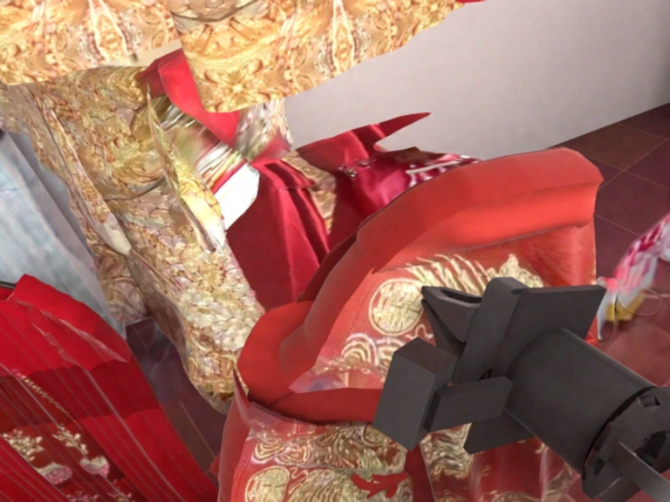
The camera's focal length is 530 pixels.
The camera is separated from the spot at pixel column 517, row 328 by 27.2 centimeters.
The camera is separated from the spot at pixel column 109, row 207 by 77.0 centimeters.
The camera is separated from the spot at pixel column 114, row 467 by 89.3 centimeters.
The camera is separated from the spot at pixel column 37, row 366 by 71.0 centimeters.
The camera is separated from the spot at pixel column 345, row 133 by 73.6 centimeters.
